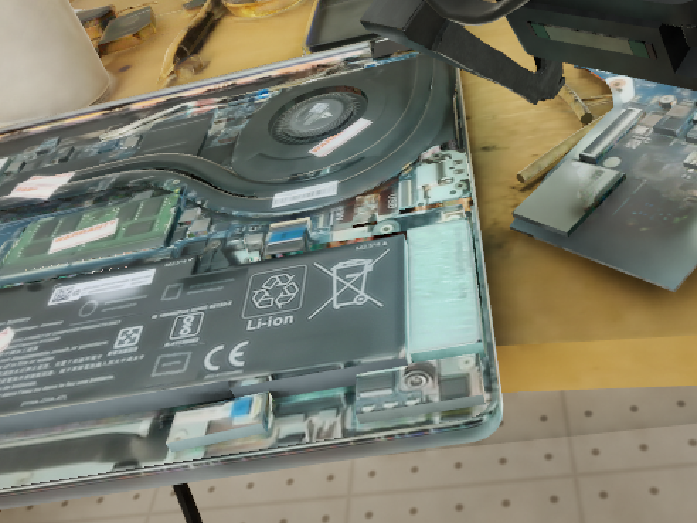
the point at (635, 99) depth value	282 millimetres
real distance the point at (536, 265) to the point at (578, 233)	17 millimetres
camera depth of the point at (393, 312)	223 millimetres
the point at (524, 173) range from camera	273 millimetres
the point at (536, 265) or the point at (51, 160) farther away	The point at (51, 160)
